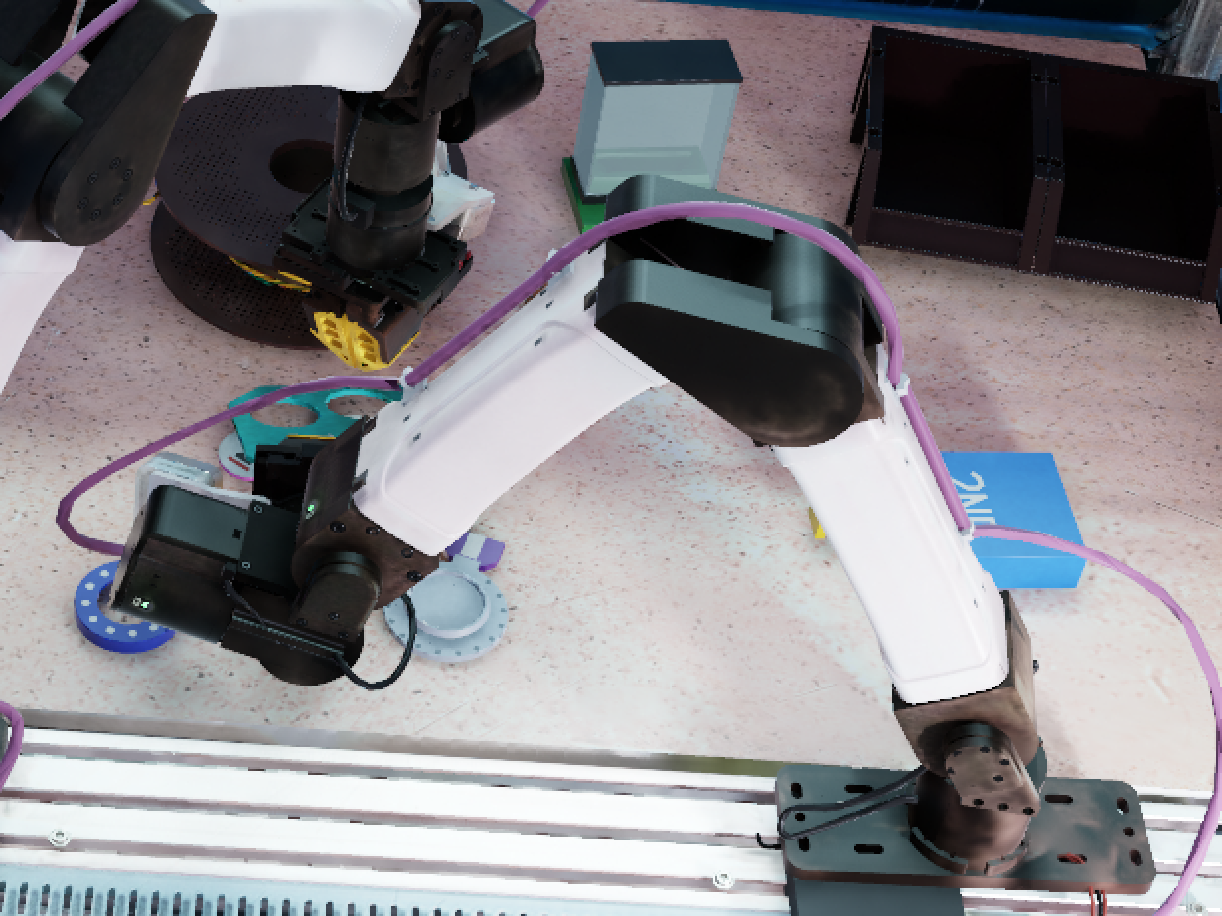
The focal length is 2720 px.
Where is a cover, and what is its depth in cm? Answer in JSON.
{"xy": [650, 96], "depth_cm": 176.2}
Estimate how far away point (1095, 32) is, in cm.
206.0
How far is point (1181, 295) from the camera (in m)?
1.78
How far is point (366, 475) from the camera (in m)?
1.30
